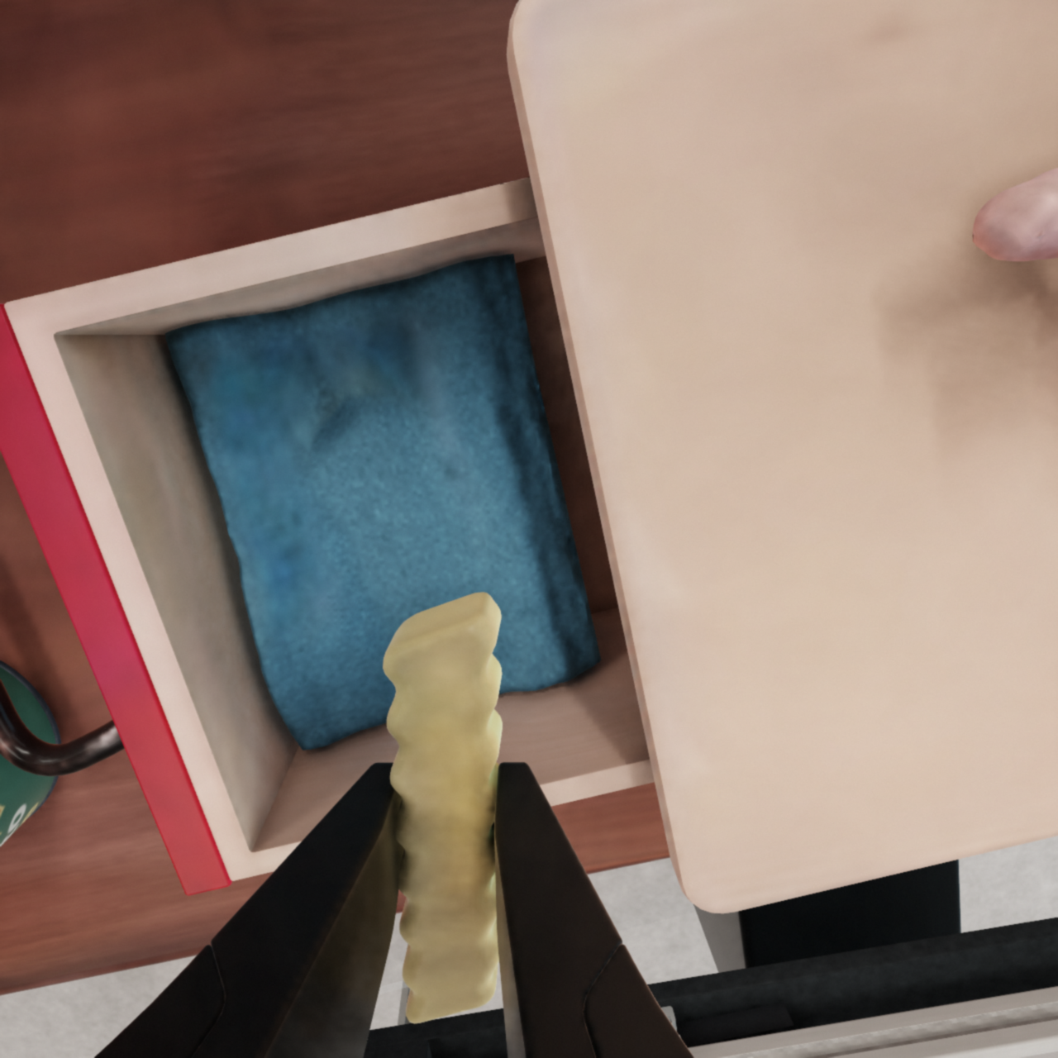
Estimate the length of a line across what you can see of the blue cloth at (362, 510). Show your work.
True size ≈ 7.6 cm
Edge pixels: (231, 541), (557, 465)
Size in pixels = √((557 - 231)² + (541 - 465)²) = 335 px
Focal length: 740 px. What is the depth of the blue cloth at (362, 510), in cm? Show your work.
Depth = focal length · true size / size in pixels = 740 · 7.6 / 335 = 16.8 cm
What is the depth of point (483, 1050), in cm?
30.3
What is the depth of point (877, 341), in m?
0.11
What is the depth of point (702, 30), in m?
0.10
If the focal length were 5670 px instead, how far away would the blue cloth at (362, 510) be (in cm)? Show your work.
Depth = focal length · true size / size in pixels = 5670 · 7.6 / 335 = 128.6 cm
